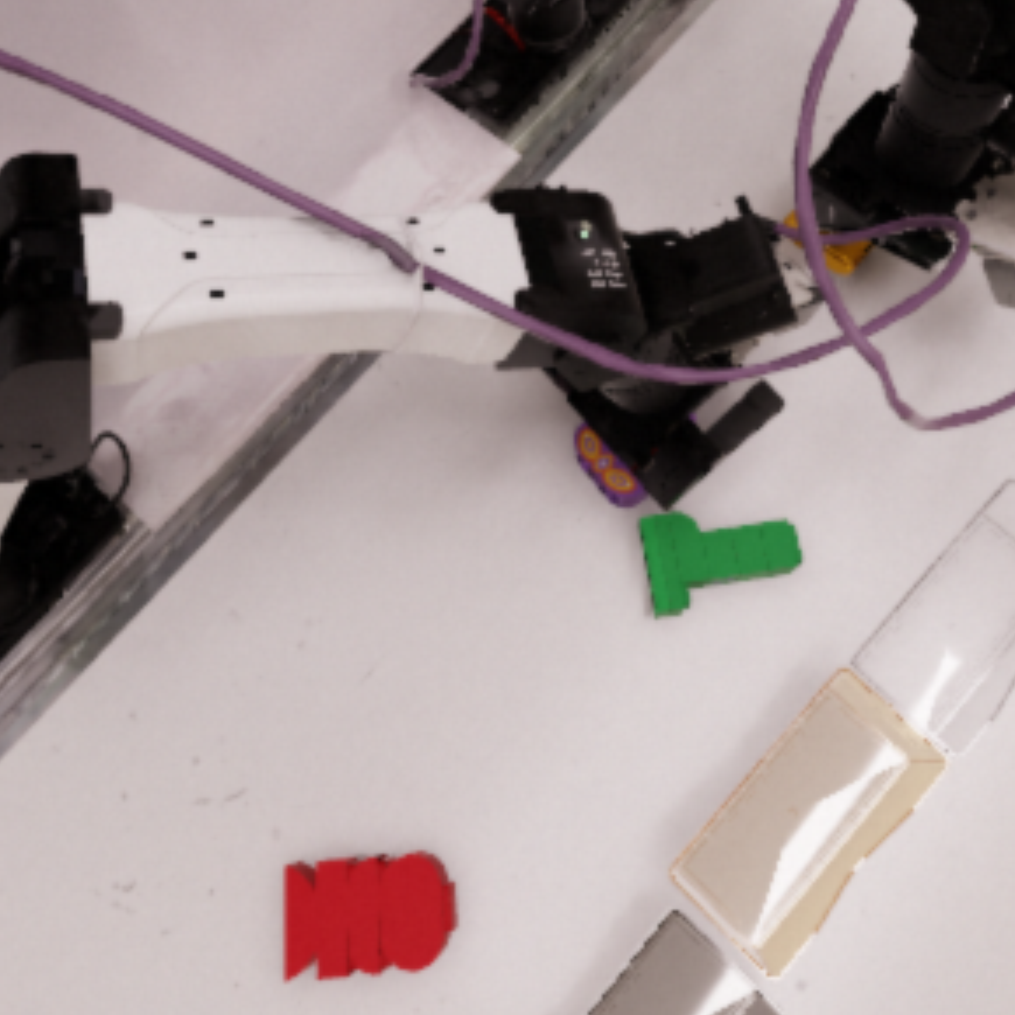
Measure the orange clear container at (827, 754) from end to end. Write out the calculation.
Physical size: about 16.3 cm
Edge pixels: (717, 930), (900, 714)
Size in the image = sqrt((900 - 717)^2 + (930 - 714)^2) = 283 px
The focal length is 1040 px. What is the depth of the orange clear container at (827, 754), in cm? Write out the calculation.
Depth = focal length * physical size / size in the image = 1040 * 16.3 / 283 = 59.9 cm
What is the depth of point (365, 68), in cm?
88.7
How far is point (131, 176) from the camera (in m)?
0.870
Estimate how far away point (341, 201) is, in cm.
84.2
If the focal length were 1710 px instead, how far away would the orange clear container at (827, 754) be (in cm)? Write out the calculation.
Depth = focal length * physical size / size in the image = 1710 * 16.3 / 283 = 98.5 cm
